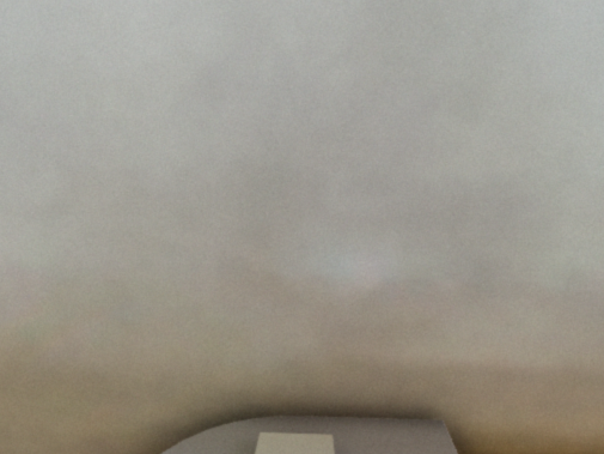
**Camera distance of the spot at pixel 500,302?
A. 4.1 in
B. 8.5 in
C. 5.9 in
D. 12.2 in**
A.

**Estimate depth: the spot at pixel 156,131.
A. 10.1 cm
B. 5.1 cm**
A.

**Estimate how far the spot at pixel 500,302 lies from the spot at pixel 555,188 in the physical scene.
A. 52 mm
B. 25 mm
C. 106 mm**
B.

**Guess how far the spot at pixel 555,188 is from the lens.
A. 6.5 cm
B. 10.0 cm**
B.

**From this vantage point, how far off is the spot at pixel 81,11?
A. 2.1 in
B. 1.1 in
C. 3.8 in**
C.

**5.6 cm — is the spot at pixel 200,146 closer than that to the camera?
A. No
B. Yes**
A.

